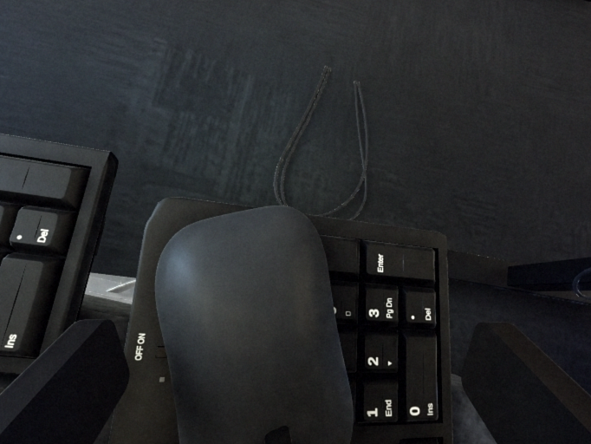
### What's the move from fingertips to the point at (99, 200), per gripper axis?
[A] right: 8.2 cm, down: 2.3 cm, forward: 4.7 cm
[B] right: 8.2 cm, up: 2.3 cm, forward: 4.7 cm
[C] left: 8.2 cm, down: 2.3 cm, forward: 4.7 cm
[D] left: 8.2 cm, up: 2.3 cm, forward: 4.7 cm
D

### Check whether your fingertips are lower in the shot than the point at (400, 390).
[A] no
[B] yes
A

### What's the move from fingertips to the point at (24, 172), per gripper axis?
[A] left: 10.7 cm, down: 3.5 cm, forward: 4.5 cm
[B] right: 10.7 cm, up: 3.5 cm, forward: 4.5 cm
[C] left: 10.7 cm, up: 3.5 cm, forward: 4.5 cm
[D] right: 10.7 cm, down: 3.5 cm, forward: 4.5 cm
C

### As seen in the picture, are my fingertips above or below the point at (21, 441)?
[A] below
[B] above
B

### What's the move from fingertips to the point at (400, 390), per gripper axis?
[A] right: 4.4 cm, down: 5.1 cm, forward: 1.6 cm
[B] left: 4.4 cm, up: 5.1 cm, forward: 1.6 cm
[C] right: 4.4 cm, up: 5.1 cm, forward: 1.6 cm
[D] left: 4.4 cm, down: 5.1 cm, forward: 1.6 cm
A

